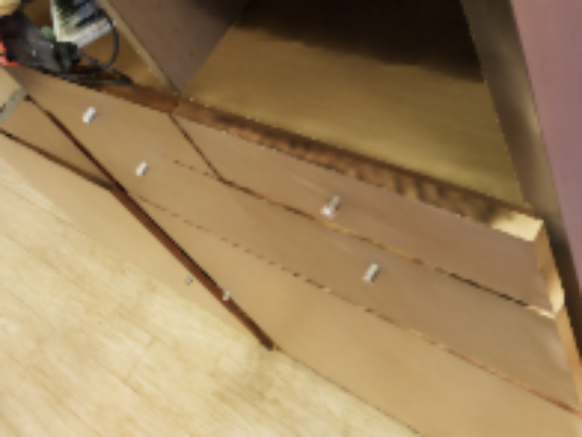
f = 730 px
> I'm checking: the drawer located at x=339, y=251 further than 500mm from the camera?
Yes.
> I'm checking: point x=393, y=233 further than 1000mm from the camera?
No.
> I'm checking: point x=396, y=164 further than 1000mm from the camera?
No.
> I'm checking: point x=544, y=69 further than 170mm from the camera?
Yes.
